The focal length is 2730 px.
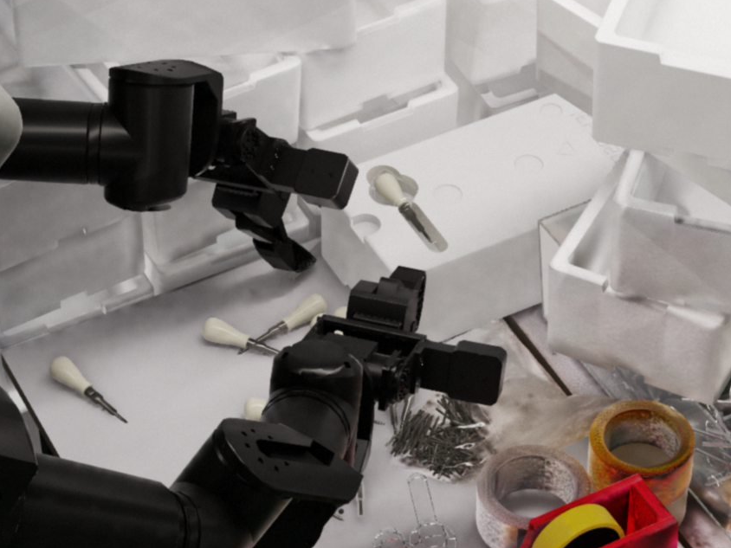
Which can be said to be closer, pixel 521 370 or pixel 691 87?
pixel 691 87

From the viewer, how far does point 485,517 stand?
2457 millimetres

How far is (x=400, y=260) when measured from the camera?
2.620 meters

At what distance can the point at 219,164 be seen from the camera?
254.1 cm

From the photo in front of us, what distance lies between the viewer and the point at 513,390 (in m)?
2.611

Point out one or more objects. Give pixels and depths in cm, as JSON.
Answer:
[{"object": "clear tape roll", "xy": [560, 473], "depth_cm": 249.5}]

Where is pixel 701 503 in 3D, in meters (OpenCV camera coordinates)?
(0.311, 0.213, 2.532)

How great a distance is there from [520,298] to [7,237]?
0.510m

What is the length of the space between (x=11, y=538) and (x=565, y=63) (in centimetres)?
77.8

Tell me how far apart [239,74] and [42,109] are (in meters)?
0.366

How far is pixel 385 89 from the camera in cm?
275.3

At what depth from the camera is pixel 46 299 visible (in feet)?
8.861

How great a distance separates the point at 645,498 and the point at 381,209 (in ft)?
1.454

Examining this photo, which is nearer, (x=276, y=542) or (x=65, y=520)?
(x=65, y=520)

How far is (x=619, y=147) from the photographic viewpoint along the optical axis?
2735 millimetres

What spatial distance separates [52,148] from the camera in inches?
95.87

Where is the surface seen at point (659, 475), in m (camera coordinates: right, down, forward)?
(0.262, 0.180, 2.435)
